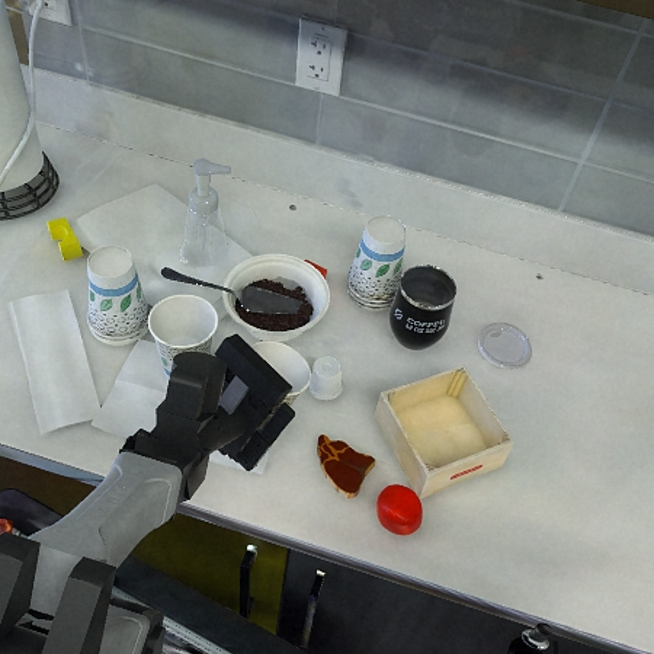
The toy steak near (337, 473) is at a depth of 1.0 meters.
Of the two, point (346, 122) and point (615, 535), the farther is point (346, 122).
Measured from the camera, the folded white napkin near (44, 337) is 1.1 meters away.
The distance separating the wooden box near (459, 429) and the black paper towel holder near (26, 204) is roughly 0.8 meters.
